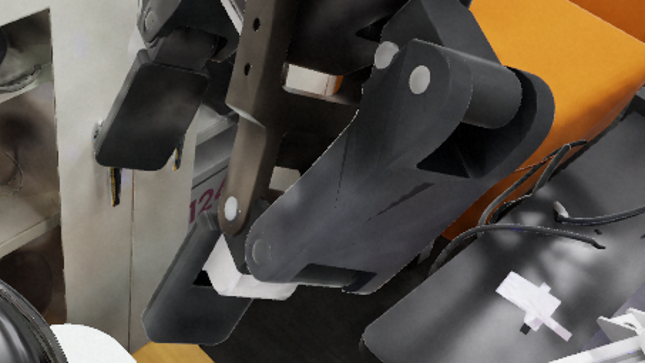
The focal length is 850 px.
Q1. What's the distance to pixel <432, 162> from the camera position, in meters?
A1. about 0.143 m

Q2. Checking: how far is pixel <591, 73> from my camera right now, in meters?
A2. about 1.826 m

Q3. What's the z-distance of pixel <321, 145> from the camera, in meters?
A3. about 0.179 m

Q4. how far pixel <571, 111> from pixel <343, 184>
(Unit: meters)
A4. about 1.685 m

